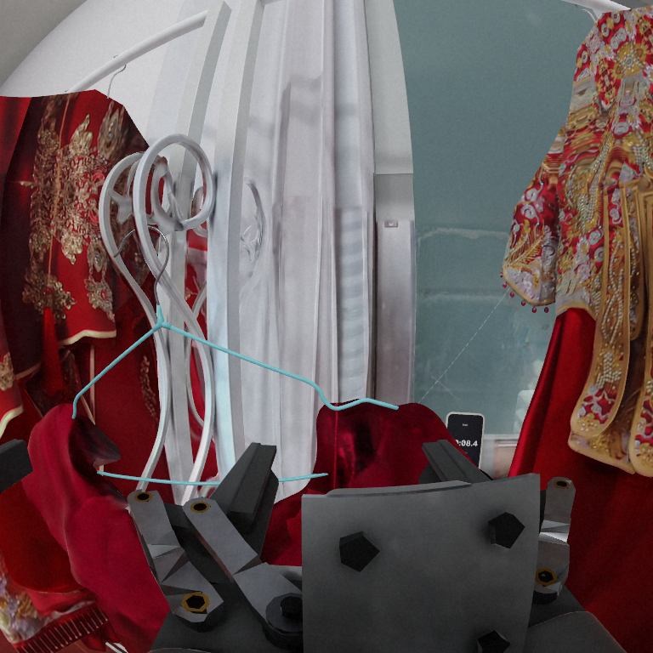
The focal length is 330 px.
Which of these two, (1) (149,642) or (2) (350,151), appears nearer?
(1) (149,642)

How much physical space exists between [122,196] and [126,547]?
1.020 feet

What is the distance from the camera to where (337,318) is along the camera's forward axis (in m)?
0.52

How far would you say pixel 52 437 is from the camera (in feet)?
0.71

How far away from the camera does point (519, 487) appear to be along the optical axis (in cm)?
2.9

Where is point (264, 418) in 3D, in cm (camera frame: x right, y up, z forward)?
(-11.3, -16.8, 57.1)

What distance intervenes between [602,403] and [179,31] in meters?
0.73

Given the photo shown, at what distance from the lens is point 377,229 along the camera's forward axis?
58.8 centimetres

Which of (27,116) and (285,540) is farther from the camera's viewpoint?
(27,116)

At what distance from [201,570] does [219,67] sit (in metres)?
0.79

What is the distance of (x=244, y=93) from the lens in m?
0.29

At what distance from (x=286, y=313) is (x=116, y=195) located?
0.895 ft

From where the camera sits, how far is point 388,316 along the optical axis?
0.59m

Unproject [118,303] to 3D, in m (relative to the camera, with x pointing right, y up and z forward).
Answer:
(-0.285, 0.032, 0.383)

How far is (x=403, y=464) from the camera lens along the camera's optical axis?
0.22 meters

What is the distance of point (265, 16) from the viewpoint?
19.01 inches
